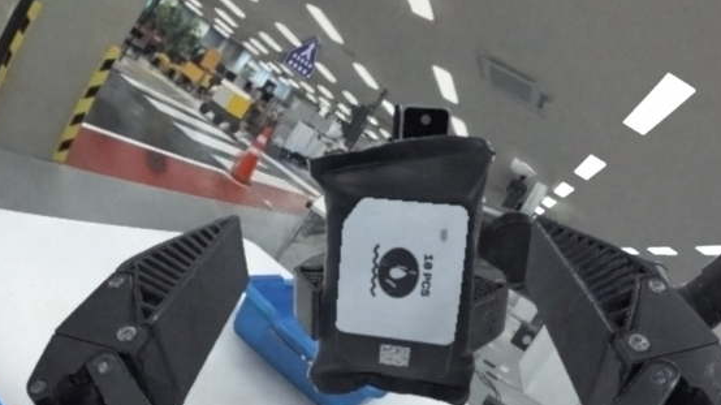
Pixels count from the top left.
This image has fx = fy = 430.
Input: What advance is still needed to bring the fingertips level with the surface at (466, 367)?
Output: 0.005 metres
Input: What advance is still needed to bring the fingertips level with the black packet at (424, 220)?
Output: 0.023 metres
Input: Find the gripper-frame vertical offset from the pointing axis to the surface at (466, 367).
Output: 0.080 metres down
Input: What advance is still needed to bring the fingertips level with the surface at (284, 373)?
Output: 0.237 metres
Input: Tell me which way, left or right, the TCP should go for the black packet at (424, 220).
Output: right
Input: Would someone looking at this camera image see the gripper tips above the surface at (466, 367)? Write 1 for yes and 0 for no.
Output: 1
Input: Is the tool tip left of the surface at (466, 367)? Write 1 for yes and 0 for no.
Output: 1
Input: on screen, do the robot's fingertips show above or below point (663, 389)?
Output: above
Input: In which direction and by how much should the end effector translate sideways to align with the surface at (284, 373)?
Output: 0.142 metres left
